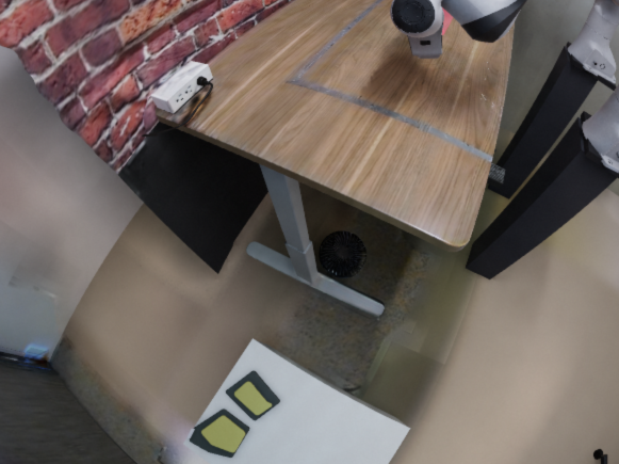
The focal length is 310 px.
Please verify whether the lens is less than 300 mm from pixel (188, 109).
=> No.
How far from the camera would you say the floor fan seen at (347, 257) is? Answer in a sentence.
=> Seen from the camera, the floor fan seen at (347, 257) lies at a depth of 1288 mm.
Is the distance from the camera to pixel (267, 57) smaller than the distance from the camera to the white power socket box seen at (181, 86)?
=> No.
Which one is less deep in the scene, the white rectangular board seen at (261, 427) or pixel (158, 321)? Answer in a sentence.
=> Comparing the white rectangular board seen at (261, 427) with pixel (158, 321), the nearer to the camera is the white rectangular board seen at (261, 427).
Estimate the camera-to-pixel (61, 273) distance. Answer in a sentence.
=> Along the camera's viewing axis, pixel (61, 273) is 1206 mm out.
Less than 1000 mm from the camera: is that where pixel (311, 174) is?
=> Yes.
